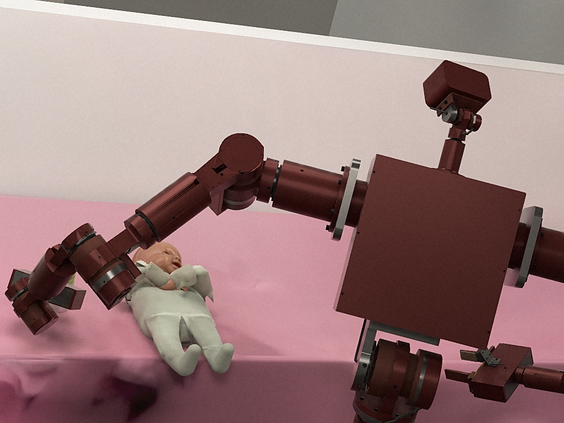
Of the baby doll at 177,311 and point 363,219, the camera is closer to point 363,219.
Given point 28,204 and point 204,311, the farther one from the lens is point 28,204.
The range from the camera to point 554,354 is eleven feet.
Given point 538,245 and point 114,321, the farther one from the lens is point 114,321.
From where the picture was taken, point 440,272 is about eight feet away.
The 3D distance between point 28,204 and the baby doll at 177,311 comes to two feet.
